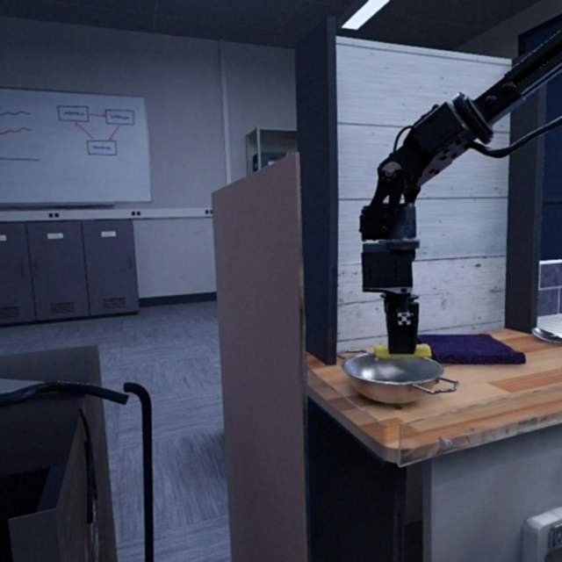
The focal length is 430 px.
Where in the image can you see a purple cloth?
[488, 345]

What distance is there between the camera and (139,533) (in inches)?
43.71

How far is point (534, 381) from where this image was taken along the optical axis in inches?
18.01

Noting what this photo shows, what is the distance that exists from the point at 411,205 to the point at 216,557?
0.99 m

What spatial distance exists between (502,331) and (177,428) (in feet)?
4.51

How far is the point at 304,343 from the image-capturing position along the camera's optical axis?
414mm

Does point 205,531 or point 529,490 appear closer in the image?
point 529,490

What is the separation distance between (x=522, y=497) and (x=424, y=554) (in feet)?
0.36

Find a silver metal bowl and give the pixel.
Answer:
[402, 374]

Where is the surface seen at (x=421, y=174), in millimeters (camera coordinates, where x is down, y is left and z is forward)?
(-95, -124, 380)

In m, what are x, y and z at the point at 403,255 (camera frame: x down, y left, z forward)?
(-0.023, -0.114, 0.398)

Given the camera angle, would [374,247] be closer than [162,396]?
Yes

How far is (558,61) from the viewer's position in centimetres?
30.9

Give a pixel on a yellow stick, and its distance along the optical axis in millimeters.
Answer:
(380, 349), 418 millimeters

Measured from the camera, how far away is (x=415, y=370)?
17.95 inches

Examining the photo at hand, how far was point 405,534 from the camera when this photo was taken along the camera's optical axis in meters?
0.68

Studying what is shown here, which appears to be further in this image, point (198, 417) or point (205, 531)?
point (198, 417)

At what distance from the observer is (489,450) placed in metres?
0.39

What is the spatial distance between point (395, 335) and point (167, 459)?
1.29m

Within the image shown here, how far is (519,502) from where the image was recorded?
40.9 cm
